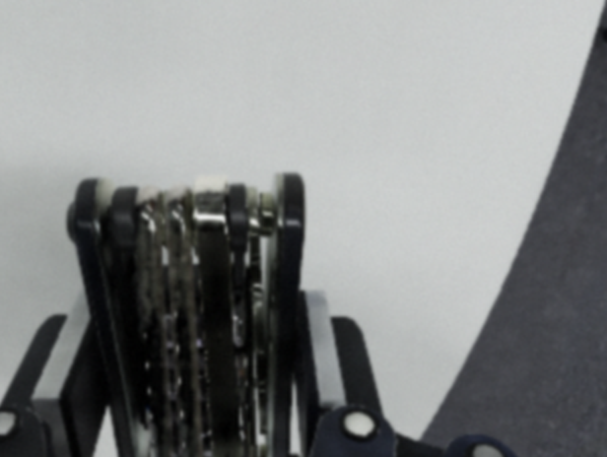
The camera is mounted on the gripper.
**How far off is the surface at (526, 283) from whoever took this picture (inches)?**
44.3 in.

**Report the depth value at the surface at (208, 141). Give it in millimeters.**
179 mm.

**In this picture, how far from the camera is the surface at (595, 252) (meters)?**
1.102 m.

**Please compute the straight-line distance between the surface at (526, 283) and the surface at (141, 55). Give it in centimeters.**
106.7 cm.

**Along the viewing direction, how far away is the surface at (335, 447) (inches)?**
3.6 in.

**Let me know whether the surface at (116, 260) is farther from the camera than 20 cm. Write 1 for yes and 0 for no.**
0

